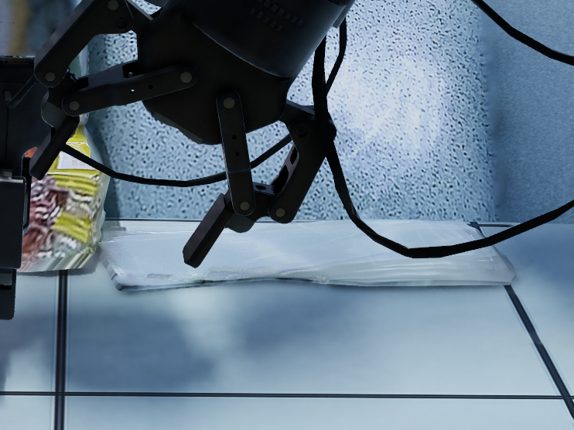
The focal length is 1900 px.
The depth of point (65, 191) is 143 cm.
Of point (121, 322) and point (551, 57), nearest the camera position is point (551, 57).
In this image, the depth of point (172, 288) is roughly 144 cm.
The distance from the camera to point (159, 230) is 153 cm.
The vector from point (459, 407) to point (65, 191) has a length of 35 cm.
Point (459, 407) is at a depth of 128 cm.
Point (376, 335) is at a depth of 138 cm.
